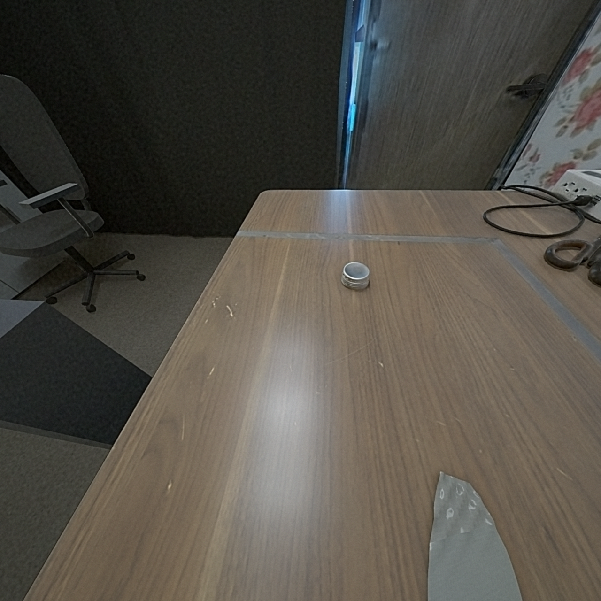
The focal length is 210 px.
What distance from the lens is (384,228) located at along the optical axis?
40.2 centimetres

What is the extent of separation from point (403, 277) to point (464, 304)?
81 millimetres

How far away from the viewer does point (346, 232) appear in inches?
15.69

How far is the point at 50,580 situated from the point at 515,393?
37.9cm

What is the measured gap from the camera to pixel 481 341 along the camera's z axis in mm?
235

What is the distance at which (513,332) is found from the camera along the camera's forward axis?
0.792ft

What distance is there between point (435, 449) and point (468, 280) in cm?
23.6

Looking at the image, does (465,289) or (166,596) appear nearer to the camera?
(166,596)

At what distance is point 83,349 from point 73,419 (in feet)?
0.38

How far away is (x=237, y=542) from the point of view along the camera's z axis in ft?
0.47

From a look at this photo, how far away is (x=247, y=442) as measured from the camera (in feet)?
0.59

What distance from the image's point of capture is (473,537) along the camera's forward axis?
0.14 m

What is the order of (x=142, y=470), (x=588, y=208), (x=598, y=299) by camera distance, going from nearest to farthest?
(x=142, y=470)
(x=598, y=299)
(x=588, y=208)

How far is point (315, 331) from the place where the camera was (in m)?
0.25

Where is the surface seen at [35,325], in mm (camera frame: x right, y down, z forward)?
(-378, 35, 302)

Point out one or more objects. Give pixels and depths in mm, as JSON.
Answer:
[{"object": "silver bottle cap", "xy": [358, 272], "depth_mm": 292}, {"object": "grey duct tape", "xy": [477, 549], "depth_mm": 136}]

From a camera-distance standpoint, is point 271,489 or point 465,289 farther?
point 465,289

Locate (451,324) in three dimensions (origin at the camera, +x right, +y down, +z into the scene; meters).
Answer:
(0.181, 0.029, 0.252)
